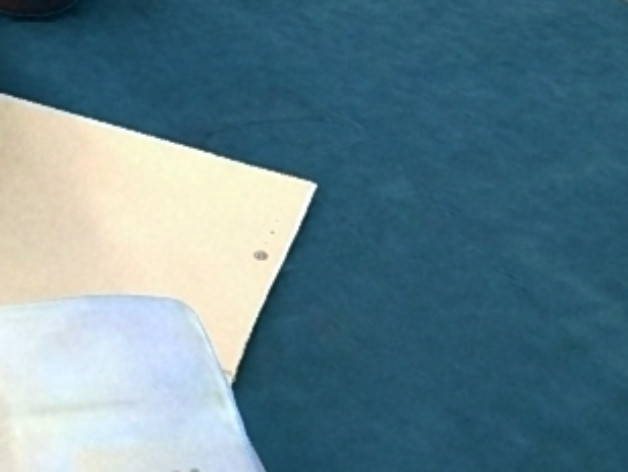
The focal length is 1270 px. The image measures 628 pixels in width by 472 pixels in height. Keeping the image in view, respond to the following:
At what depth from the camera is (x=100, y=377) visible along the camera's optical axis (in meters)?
0.36

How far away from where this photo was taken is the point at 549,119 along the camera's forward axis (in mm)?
737

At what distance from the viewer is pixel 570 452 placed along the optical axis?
0.52 metres

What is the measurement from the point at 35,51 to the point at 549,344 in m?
0.33

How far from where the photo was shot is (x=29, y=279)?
545mm

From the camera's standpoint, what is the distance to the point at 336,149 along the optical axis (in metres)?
0.67

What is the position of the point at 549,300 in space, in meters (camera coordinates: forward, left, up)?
(0.602, -0.112, -0.030)

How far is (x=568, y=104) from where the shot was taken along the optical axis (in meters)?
0.75

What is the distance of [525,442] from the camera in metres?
0.53

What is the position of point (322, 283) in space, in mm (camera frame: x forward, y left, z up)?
(584, -4, -21)

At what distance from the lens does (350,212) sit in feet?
2.07

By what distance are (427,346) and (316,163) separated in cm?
14.0

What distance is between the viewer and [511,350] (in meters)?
0.57

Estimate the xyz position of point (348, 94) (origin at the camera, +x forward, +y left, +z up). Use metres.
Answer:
(0.722, -0.020, 0.081)
